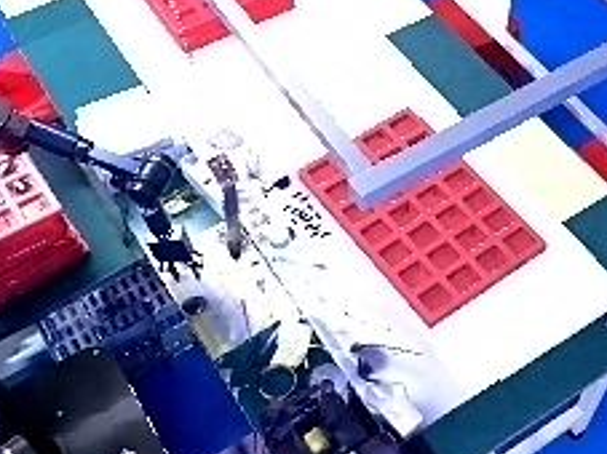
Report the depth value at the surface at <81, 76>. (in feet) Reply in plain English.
Looking through the camera, the surface at <81, 76> is about 8.5 feet away.
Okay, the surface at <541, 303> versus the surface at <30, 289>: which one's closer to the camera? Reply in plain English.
In this photo, of the surface at <541, 303> and the surface at <30, 289>, the one closer to the camera is the surface at <541, 303>.
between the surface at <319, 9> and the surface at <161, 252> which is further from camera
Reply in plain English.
In this photo, of the surface at <319, 9> and the surface at <161, 252>, the more distant one is the surface at <319, 9>.
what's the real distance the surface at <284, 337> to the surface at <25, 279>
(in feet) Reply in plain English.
The real-world distance between the surface at <284, 337> and the surface at <25, 279> is approximately 2.3 feet.
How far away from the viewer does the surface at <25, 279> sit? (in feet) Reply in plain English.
Looking through the camera, the surface at <25, 279> is about 7.5 feet away.
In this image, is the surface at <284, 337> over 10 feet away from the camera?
No.
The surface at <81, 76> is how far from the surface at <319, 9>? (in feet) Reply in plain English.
The vector from the surface at <319, 9> to the surface at <81, 76> has a length of 2.3 feet.
